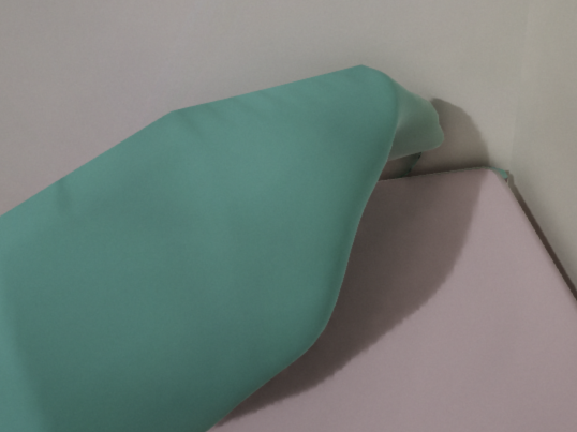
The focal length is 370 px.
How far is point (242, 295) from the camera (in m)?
0.11
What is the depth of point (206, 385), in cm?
10.9
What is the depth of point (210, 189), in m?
0.12
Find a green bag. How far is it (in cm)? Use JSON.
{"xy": [92, 348], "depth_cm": 9.8}
